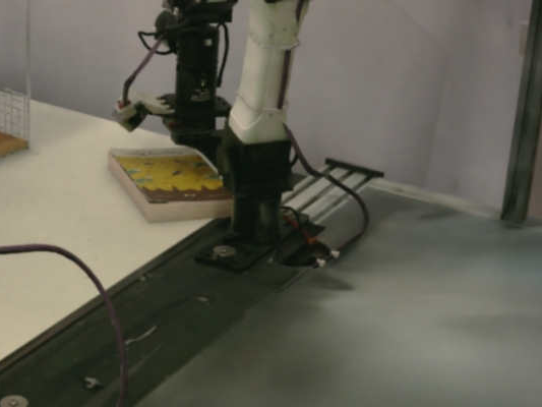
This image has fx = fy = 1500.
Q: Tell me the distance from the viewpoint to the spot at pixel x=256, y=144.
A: 6.1 ft
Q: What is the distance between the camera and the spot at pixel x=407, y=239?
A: 6.5 ft
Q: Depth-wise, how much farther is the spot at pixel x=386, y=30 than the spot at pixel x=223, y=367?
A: 1.6 ft
